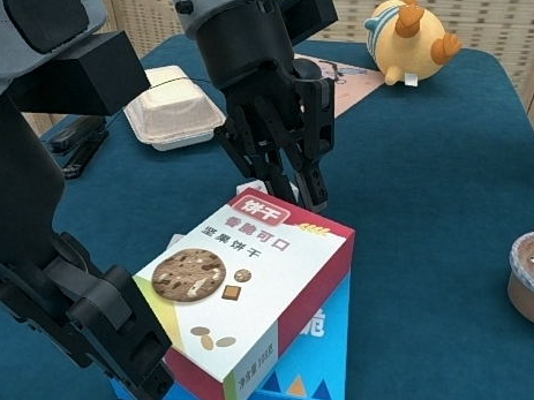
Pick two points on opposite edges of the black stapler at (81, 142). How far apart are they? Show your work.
Physical size ≈ 5.5 cm
Endpoints: (67, 124), (93, 158)
Apparent size = √((93 - 67)² + (158 - 124)²) = 43 px
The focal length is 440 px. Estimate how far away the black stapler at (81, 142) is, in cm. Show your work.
Depth = focal length × physical size / apparent size = 440 × 5.5 / 43 = 56.3 cm
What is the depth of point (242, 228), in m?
0.342
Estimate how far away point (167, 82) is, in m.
0.638
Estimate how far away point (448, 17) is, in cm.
121.5
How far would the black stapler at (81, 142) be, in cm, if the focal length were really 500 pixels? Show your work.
Depth = focal length × physical size / apparent size = 500 × 5.5 / 43 = 64.0 cm
